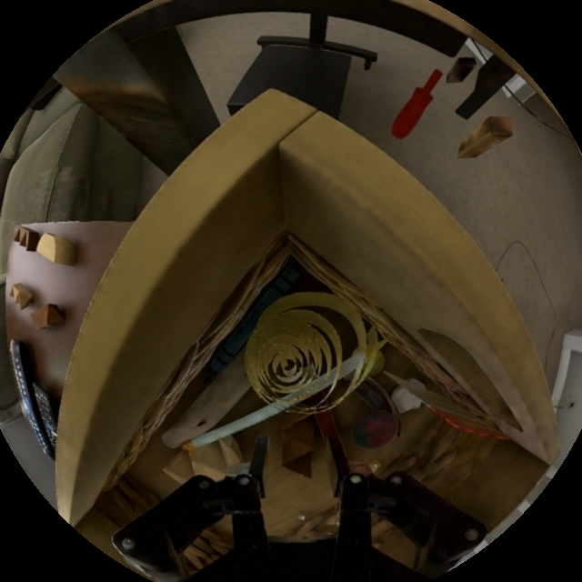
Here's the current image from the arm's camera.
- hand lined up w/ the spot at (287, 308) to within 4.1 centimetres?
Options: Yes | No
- No
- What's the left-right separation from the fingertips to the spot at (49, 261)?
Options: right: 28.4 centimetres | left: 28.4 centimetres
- left: 28.4 centimetres
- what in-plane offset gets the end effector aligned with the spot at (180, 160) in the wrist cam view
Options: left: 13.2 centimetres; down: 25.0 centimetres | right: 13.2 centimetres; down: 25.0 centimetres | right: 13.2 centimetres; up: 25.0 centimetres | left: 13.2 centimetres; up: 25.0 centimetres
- left: 13.2 centimetres; up: 25.0 centimetres
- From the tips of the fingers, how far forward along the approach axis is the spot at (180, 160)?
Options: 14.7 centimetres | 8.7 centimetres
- 8.7 centimetres
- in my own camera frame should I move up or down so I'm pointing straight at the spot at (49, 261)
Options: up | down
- up
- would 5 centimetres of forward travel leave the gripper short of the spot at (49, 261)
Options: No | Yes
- No
